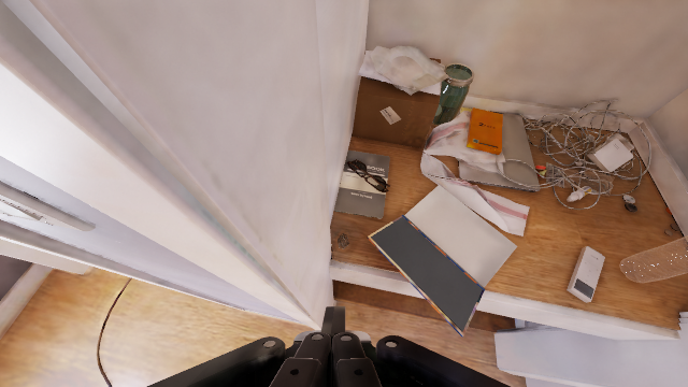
The range from the camera to the cardboard box located at (374, 100) is 654 mm.
The distance from the camera to the clear bottle located at (644, 264) comes out to 529 mm.
The estimated depth of the grey booklet located at (354, 192) from the camera is 676 mm.
From the viewpoint of this photo, point (281, 355) is 96 mm away.
Comparing the grey laptop located at (521, 171) with the book located at (429, 238), the nearer to the camera is the book.
The picture puts the tangled white cables located at (538, 123) at a depth of 787 mm.
In this image, the depth of the crumpled white sheet located at (499, 209) is roughly 642 mm.
Looking through the camera, point (538, 330) is about 908 mm away.
